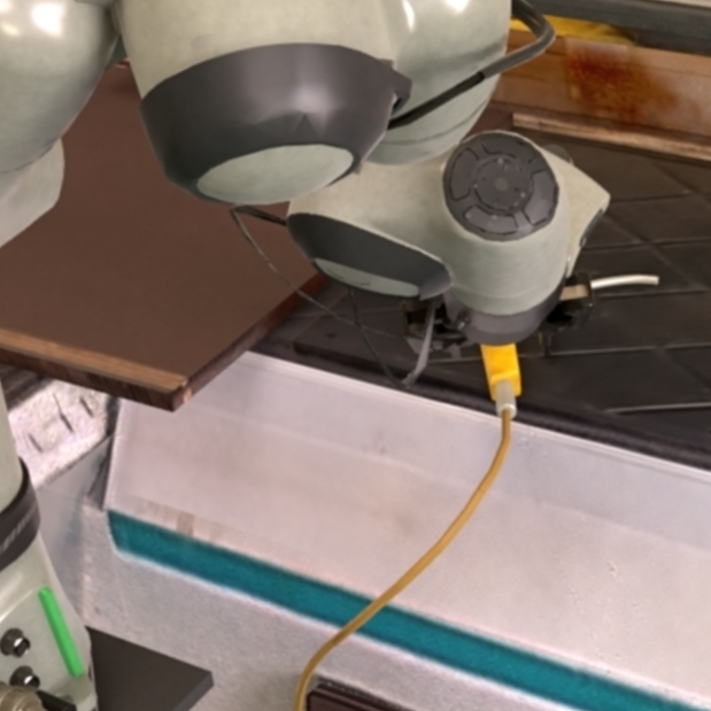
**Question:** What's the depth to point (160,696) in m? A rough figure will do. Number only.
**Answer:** 1.2

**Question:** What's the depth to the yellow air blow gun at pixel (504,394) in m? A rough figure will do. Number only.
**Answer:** 1.4

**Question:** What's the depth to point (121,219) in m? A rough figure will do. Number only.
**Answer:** 1.8

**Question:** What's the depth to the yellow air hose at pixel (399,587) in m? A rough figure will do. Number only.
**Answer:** 1.4

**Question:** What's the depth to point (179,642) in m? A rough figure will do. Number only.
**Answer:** 1.7

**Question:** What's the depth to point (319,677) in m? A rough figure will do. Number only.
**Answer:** 1.6

